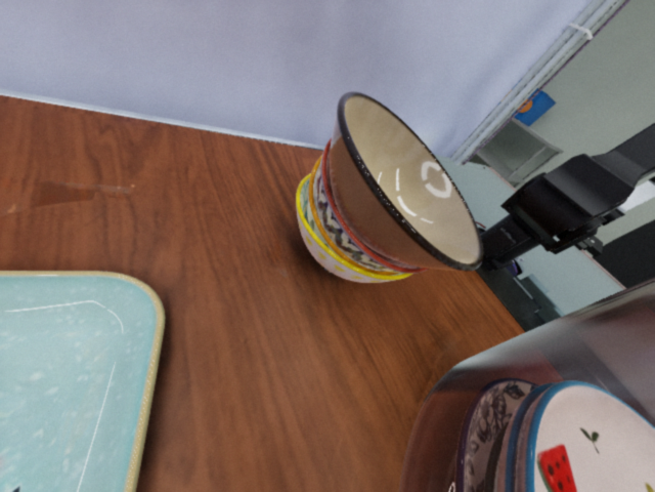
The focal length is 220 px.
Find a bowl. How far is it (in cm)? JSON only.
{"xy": [401, 206], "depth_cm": 19.0}
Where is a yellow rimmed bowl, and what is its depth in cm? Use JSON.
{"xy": [335, 262], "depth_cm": 15.2}
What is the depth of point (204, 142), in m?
0.255
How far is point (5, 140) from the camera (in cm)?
16.6
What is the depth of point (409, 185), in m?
0.191
